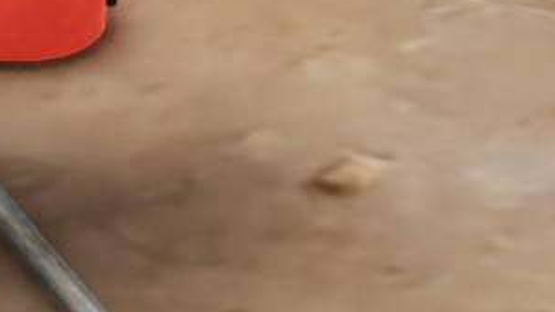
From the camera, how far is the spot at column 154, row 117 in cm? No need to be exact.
78
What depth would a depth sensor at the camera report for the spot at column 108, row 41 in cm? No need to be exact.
83
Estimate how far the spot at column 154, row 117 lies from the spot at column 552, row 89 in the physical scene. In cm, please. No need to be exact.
12
